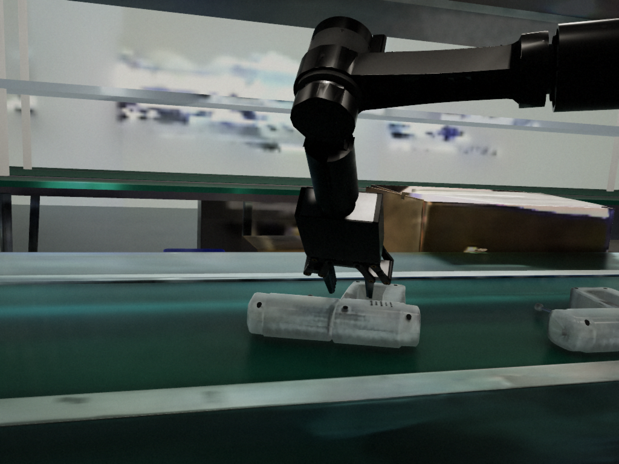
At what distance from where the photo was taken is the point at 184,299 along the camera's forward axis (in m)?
0.832

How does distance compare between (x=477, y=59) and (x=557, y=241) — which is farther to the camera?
(x=557, y=241)

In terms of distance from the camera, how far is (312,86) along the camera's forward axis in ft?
1.465

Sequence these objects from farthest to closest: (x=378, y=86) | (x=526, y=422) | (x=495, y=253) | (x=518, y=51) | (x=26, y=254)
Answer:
(x=495, y=253) > (x=26, y=254) > (x=526, y=422) > (x=378, y=86) > (x=518, y=51)

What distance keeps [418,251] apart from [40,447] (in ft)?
3.527

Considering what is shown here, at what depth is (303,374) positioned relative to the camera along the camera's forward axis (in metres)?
0.591

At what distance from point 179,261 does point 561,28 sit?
33.37 inches

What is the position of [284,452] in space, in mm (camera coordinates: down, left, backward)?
(181, 21, -440)

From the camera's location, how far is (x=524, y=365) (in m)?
0.652

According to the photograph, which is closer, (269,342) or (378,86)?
(378,86)

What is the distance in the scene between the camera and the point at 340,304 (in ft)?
2.229

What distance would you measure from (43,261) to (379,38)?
0.813 metres

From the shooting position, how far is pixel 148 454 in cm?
42.6

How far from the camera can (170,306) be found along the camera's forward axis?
2.622 ft

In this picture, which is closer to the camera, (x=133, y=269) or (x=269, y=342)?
(x=269, y=342)

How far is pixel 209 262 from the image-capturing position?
108.8cm

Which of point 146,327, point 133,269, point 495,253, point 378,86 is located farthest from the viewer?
point 495,253

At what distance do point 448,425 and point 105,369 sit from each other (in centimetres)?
35.9

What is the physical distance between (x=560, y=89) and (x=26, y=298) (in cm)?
75.5

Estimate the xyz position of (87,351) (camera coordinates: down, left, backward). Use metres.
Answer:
(0.138, 0.257, -0.620)

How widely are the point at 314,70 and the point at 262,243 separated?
205.5 cm

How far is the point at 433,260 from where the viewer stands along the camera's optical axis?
1238 millimetres

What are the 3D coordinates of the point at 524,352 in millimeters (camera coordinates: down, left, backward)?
(157, -279, -695)
